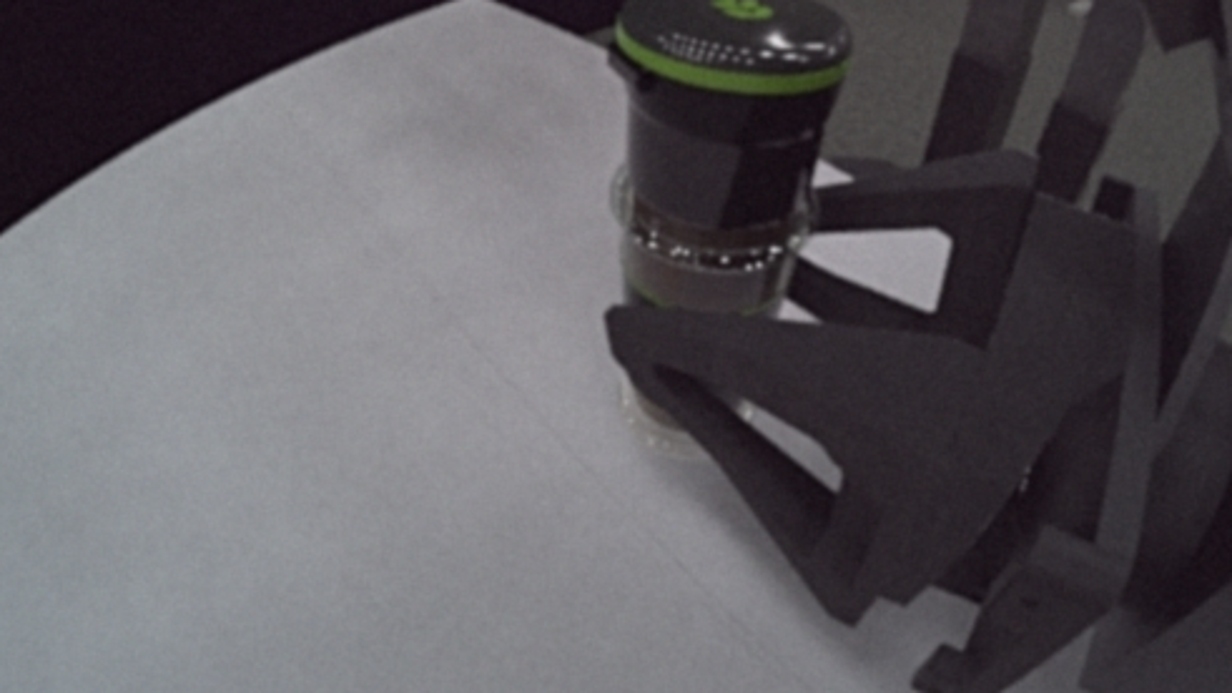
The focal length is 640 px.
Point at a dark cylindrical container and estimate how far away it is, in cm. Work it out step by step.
Location: (731, 232)
Endpoints: (624, 136), (820, 154)
Size in the image = √((820 − 624)² + (154 − 136)²) = 197 px
Physical size ≈ 3.4 cm
Depth = focal length × physical size / size in the image = 640 × 3.4 / 197 = 11.0 cm
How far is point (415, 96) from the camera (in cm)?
37.0
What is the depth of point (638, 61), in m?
0.093
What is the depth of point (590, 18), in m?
1.522
